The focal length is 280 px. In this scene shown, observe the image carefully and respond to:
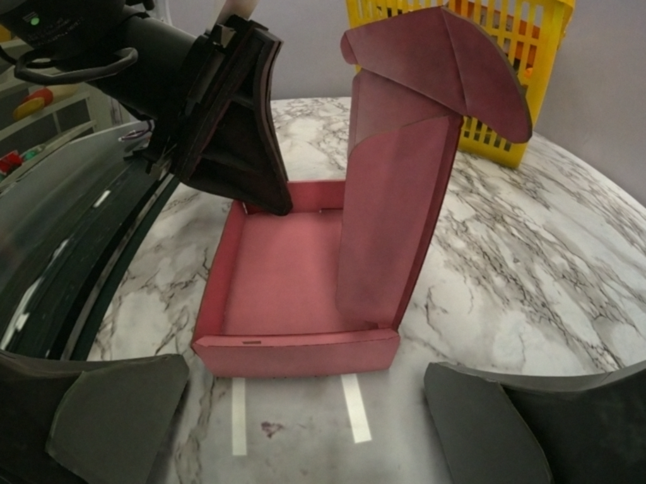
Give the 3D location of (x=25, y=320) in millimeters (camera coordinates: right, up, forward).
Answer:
(-221, -58, 118)

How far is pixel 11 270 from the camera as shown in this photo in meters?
0.154

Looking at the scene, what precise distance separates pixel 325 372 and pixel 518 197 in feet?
0.848

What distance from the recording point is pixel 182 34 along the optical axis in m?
0.115

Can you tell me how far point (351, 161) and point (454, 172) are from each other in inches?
10.38

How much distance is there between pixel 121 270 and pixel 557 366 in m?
0.304

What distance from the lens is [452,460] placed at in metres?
0.067

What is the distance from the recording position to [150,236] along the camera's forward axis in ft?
0.639

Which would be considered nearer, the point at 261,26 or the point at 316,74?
the point at 261,26

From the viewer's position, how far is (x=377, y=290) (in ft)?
0.292

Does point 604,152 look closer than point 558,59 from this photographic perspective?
Yes

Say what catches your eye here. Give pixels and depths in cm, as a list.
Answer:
- yellow basket [552, 30]: 16.1 cm

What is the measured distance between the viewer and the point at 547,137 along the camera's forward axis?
1.586ft

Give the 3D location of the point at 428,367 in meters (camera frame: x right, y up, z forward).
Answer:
(0.042, -0.050, 0.100)

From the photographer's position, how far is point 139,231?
230 millimetres

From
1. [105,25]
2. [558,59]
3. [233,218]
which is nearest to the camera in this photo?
[105,25]

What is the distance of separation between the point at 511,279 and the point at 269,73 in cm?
20.0

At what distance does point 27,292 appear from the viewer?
134mm
